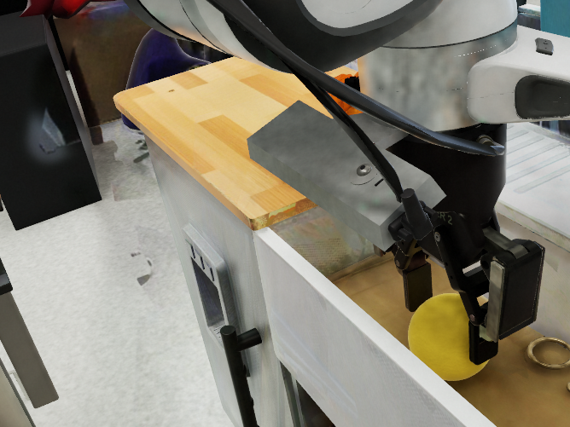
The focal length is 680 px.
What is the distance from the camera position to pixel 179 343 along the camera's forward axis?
1325mm

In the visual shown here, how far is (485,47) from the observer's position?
0.34m

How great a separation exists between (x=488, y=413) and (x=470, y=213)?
0.509 ft

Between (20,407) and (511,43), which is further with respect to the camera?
(511,43)

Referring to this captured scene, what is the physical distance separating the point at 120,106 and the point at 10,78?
3.261 ft

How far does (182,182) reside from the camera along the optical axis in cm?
74.2

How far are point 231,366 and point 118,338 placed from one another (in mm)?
756

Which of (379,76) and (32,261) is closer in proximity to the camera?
(379,76)

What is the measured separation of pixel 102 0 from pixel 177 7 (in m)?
1.96

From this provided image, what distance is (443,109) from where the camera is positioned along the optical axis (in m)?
0.36

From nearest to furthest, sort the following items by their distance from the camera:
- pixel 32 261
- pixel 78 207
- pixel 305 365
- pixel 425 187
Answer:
pixel 425 187, pixel 305 365, pixel 32 261, pixel 78 207

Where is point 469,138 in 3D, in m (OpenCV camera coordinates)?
(0.101, -0.041, 0.371)

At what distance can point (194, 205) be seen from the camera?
0.73 m

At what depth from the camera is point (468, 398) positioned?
47.2 centimetres

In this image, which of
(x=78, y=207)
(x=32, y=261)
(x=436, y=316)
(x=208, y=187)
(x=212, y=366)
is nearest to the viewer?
(x=436, y=316)

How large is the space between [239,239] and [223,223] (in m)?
0.04

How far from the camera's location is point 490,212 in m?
0.40

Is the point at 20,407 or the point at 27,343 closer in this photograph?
the point at 20,407

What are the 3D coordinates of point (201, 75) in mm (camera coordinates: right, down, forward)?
(-104, -173, 872)

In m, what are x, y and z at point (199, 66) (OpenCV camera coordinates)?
(-0.243, -0.419, 1.986)

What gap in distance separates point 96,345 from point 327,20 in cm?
119.7

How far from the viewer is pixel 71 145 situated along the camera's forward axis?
5.939ft

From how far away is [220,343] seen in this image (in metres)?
0.81
